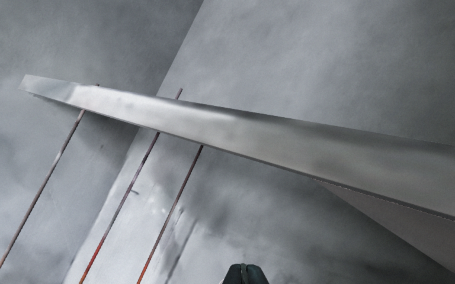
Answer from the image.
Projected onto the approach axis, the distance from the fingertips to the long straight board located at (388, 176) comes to 28 cm.
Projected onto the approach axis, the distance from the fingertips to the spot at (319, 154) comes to 35 cm.
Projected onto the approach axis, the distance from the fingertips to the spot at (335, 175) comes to 31 cm.
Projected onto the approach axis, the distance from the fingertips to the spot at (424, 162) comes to 27 cm.
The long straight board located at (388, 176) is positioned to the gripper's right.
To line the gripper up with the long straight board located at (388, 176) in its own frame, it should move 15 cm to the right and 13 cm down.
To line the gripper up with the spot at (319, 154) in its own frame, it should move 10 cm to the right and 14 cm down.
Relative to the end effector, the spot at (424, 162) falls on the right.
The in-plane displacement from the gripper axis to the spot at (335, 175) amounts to 11 cm to the right and 15 cm down.
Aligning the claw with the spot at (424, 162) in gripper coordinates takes 18 cm to the right and 11 cm down.
